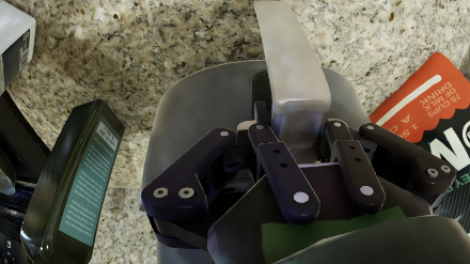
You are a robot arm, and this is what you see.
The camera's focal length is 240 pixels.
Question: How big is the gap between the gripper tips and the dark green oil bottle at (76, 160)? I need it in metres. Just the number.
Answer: 0.24

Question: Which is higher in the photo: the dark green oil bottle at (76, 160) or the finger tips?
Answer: the finger tips

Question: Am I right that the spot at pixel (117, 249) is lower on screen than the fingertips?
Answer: yes

